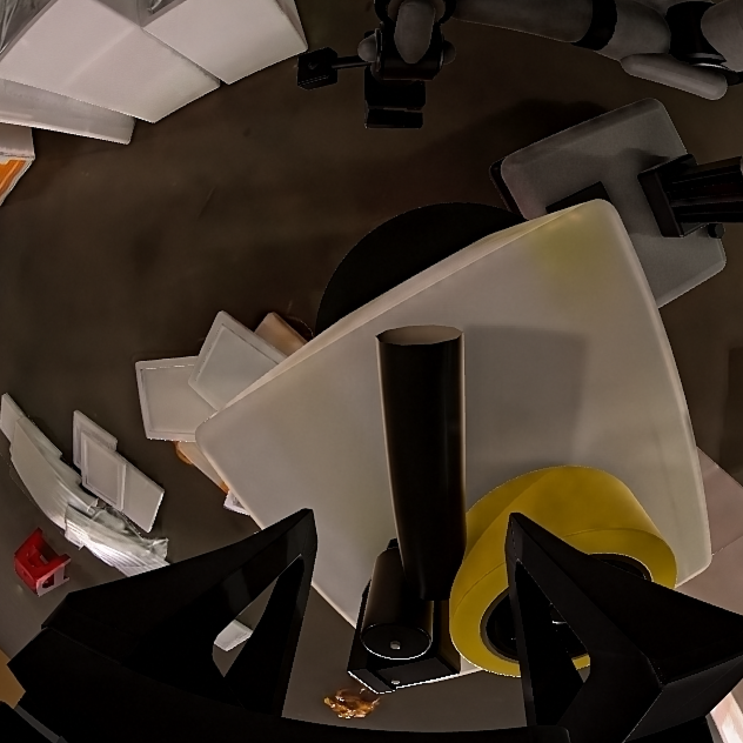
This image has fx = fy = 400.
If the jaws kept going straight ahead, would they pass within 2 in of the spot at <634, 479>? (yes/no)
No
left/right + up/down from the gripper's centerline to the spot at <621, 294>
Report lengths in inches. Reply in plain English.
Shift 3.5 in to the right and 2.5 in up.
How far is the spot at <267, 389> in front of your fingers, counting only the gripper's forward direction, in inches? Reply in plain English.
2.8 in along the approach axis.
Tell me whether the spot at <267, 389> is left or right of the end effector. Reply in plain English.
Going by the photo, left.
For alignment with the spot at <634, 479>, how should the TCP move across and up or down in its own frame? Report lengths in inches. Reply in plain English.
In the gripper's own frame, pointing the fingers straight at the spot at <634, 479> calls for a shift of 4.4 in to the right and 1.1 in down.
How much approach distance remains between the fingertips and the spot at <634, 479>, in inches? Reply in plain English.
I'd say 2.6 in.
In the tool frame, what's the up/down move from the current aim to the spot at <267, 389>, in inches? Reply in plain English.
0.6 in up relative to the gripper axis.
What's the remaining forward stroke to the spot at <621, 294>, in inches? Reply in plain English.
2.7 in in the pointing direction.
